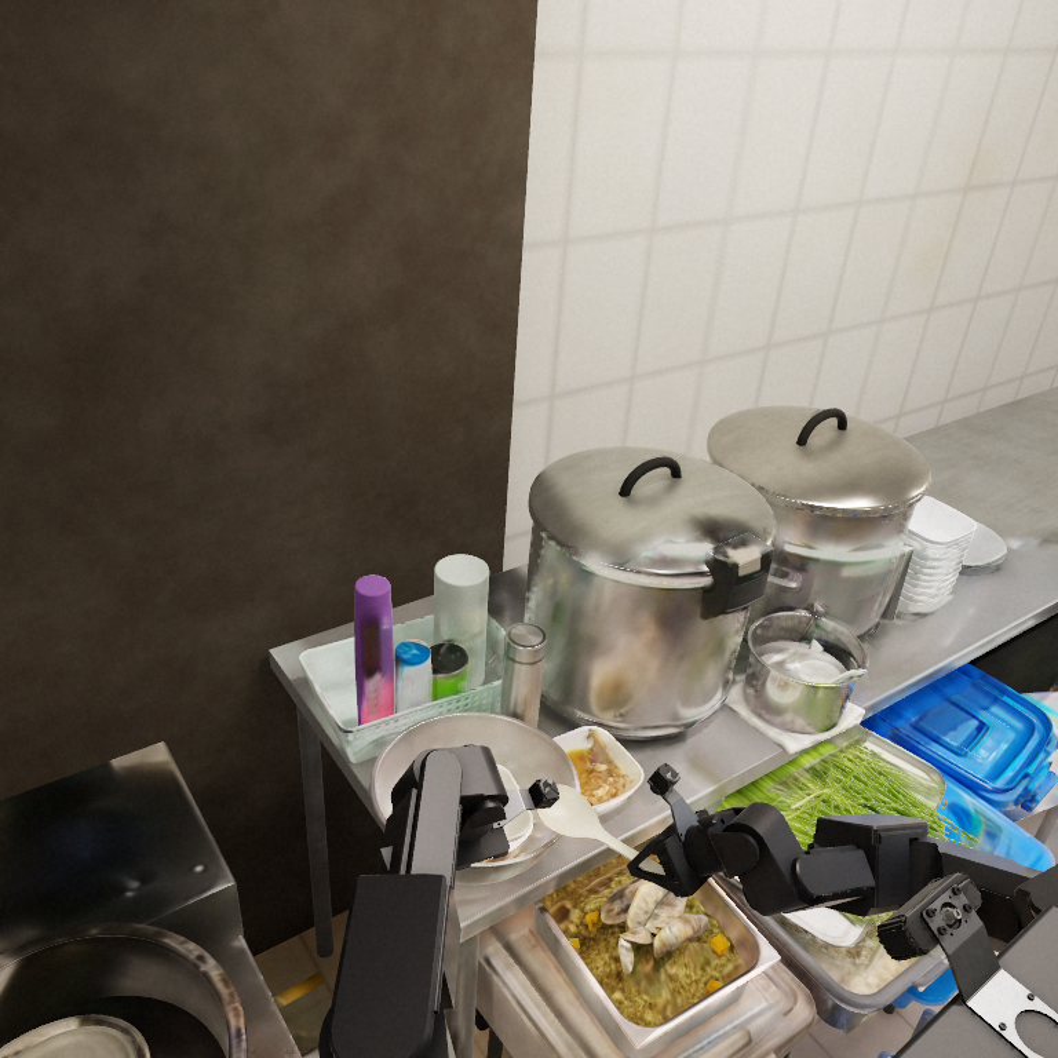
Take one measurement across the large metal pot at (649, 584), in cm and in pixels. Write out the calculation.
True span ≈ 47.7 cm
Edges: (644, 735), (654, 447)
Apparent span = √((654 − 644)² + (735 − 447)²) = 288 px
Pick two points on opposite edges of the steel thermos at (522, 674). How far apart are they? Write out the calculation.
True span ≈ 6.1 cm
Edges: (502, 673), (542, 676)
Apparent span = √((542 − 502)² + (676 − 673)²) = 40 px
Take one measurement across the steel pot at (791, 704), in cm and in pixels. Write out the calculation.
True span ≈ 18.2 cm
Edges: (749, 646), (849, 696)
Apparent span = √((849 − 749)² + (696 − 646)²) = 112 px
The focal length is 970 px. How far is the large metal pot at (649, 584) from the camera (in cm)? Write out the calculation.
Depth = focal length × true span ÷ apparent span = 970 × 47.7 ÷ 288 = 160.7 cm
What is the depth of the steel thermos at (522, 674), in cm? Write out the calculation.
Depth = focal length × true span ÷ apparent span = 970 × 6.1 ÷ 40 = 147.9 cm
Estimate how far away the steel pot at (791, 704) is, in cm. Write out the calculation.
Depth = focal length × true span ÷ apparent span = 970 × 18.2 ÷ 112 = 157.6 cm
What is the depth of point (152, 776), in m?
1.387
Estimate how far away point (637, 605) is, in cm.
143.5
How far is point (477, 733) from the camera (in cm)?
147.6
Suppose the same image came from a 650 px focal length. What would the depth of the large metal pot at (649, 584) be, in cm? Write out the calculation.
Depth = focal length × true span ÷ apparent span = 650 × 47.7 ÷ 288 = 107.7 cm
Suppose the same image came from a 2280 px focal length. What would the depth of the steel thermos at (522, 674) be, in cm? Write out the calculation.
Depth = focal length × true span ÷ apparent span = 2280 × 6.1 ÷ 40 = 347.7 cm
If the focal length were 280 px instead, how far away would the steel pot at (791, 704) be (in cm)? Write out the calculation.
Depth = focal length × true span ÷ apparent span = 280 × 18.2 ÷ 112 = 45.5 cm
